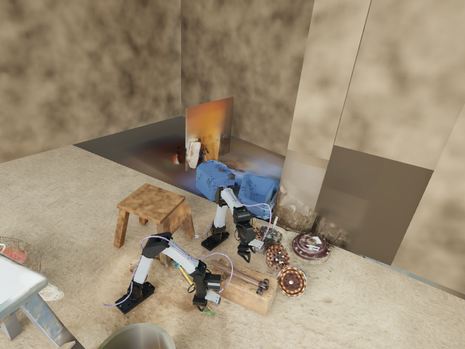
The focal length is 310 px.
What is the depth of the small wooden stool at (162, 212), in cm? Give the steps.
Real size: about 43.3 cm
Opposite edges: (118, 217), (190, 209)
Size in pixels = sqrt((190 - 118)^2 + (217 - 209)^2) = 72 px
Depth = focal length * real size / size in pixels = 310 * 43.3 / 72 = 186.4 cm
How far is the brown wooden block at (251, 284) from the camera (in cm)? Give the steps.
Real size: about 19.5 cm
Opposite edges: (242, 305), (258, 271)
Size in pixels = sqrt((258 - 242)^2 + (305 - 271)^2) = 38 px
Depth = focal length * real size / size in pixels = 310 * 19.5 / 38 = 159.1 cm
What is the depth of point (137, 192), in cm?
189.3
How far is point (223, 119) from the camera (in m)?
3.003
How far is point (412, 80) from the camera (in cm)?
157.5
